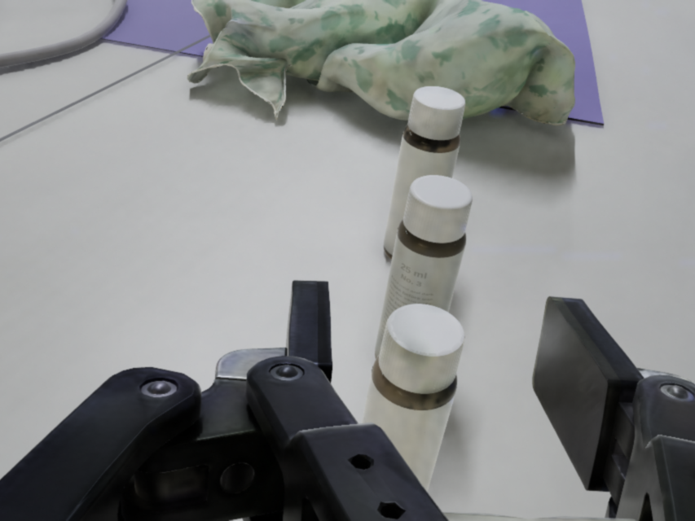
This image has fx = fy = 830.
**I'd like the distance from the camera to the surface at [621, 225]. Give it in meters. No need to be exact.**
0.42 meters.

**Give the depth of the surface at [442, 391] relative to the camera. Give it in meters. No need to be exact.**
0.22 meters.

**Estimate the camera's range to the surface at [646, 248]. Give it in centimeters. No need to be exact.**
40 centimeters.

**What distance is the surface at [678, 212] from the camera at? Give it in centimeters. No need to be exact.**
44 centimeters.

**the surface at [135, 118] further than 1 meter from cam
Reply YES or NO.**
NO.

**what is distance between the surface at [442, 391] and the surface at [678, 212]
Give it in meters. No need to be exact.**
0.27 meters.

